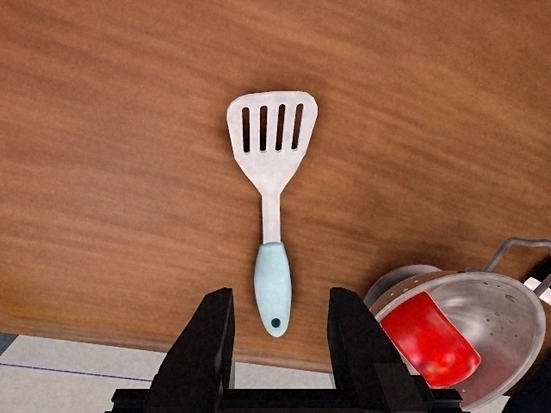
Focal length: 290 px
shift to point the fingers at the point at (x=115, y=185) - left by 7.4 cm; up by 4.5 cm
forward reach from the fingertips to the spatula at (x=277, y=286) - 2.4 cm
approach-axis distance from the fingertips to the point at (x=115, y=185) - 2.9 cm
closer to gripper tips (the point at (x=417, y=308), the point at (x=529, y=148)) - the point at (x=417, y=308)
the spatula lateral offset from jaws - left by 0.2 cm
